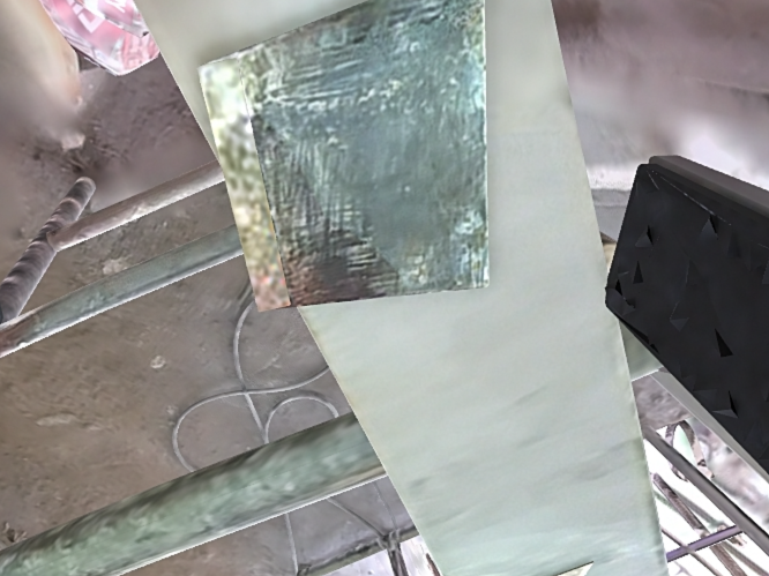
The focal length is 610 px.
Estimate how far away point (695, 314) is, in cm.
7.4
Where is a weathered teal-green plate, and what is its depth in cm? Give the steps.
Location: (389, 150)
Endpoints: (339, 11), (369, 298)
Size in the image = sqrt((369 - 339)^2 + (298 - 11)^2) = 289 px
Physical size: about 9.3 cm
Distance = focal length * physical size / size in the image = 610 * 9.3 / 289 = 19.6 cm
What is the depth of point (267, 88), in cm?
18.6
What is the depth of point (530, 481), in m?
0.29
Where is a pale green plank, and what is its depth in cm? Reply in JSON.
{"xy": [476, 461], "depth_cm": 27.6}
